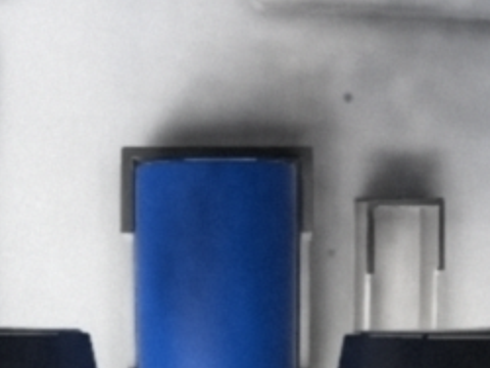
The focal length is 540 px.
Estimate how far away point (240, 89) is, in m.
0.129
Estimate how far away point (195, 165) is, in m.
0.095
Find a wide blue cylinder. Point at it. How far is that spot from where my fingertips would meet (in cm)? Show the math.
Where the fingertips would meet: pixel (217, 358), depth ≈ 8.1 cm
Wide blue cylinder: pixel (242, 210), depth ≈ 9.5 cm
Ahead = object depth − fingertip depth = 9.5 − 8.1 = 1.4 cm
Right of the fingertips ≈ 0.4 cm
Down from the fingertips ≈ -2.2 cm
Total distance = √(ahead² + right² + down²) = √(1.4² + 0.4² + (-2.2)²) = 2.6 cm
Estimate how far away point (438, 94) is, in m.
0.129
